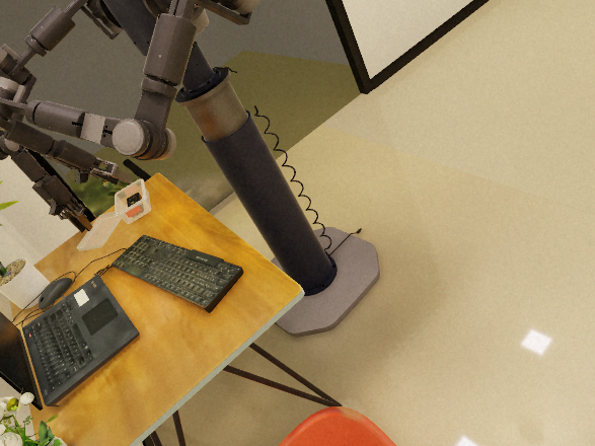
1. How far from the camera would you say the point at <145, 29> is? Reply in plain English.
The depth is 1.20 metres.
2. what depth is the tall plant at pixel <27, 280> at
Reply in plain English.
I'd say 1.29 metres.
3. What depth would a depth sensor at the camera report for the black keyboard at pixel <152, 265>? Reply in plain English.
About 1.19 metres from the camera.
